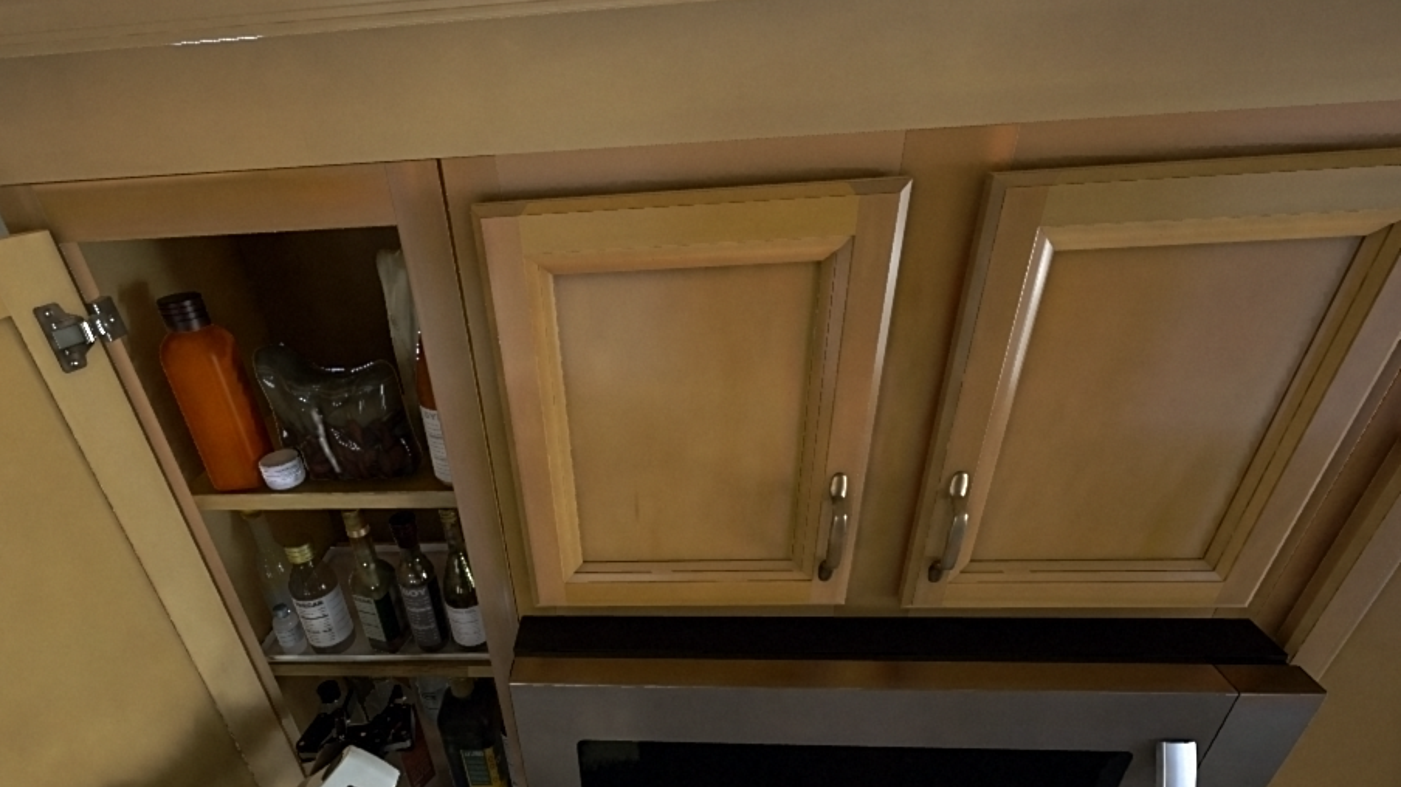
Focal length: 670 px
How long is the orange bottle located at column 209, row 358 physically?
A. 41.5 cm B. 17.2 cm C. 26.7 cm D. 11.1 cm
B
Before I do anything, I need to know how wide the cupboard door located at column 620, row 346 is.
A. 32.1 cm B. 65.6 cm
A
between the cupboard door located at column 620, row 346 and the orange bottle located at column 209, row 358 which is further from camera
A. the orange bottle B. the cupboard door
A
What depth would a depth sensor at the camera report for the microwave located at column 616, row 755?
A. 150.9 cm B. 70.9 cm C. 33.3 cm
B
